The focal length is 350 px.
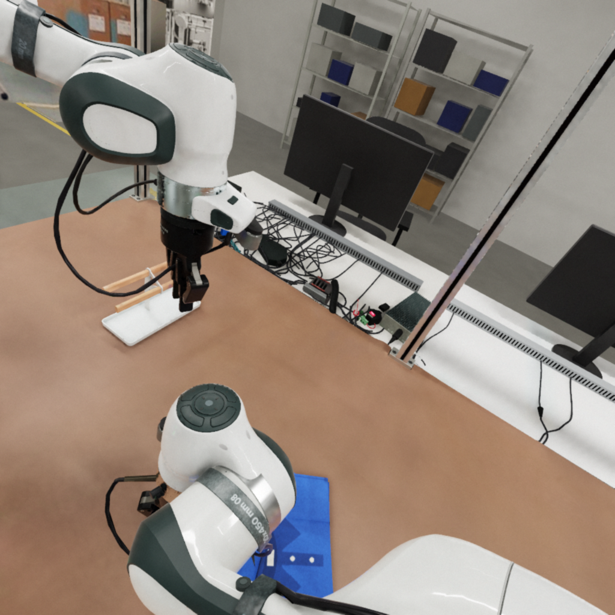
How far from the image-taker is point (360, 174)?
1.517 metres

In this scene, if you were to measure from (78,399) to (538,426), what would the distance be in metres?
1.259

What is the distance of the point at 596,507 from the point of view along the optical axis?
0.920 metres

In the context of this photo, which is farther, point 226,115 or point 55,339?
point 55,339

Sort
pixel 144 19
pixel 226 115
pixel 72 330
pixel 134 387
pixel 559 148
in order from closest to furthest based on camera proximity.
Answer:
pixel 226 115, pixel 559 148, pixel 134 387, pixel 72 330, pixel 144 19

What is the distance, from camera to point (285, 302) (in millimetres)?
1176

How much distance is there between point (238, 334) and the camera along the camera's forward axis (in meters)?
1.009

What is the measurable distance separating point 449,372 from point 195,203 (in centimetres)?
100.6

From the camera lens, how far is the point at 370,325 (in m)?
1.233

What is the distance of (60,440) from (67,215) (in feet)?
2.709

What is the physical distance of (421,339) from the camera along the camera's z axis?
103.9 cm

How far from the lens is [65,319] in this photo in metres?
0.879

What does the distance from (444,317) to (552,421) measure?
489 mm

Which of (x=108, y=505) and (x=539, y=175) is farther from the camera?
(x=539, y=175)

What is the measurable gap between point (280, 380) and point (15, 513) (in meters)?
0.556

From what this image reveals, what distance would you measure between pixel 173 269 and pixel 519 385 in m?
1.198

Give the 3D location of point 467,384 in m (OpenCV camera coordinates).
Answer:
(0.520, 0.249, 1.152)

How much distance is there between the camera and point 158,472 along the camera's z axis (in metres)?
0.452

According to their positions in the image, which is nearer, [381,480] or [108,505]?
[108,505]

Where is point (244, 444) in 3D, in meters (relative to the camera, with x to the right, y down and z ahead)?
(-0.068, 0.148, 0.383)

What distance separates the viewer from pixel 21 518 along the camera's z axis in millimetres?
575

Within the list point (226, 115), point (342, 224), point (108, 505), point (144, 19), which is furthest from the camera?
point (342, 224)

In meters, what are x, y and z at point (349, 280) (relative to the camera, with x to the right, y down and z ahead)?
(0.166, -0.109, 1.413)
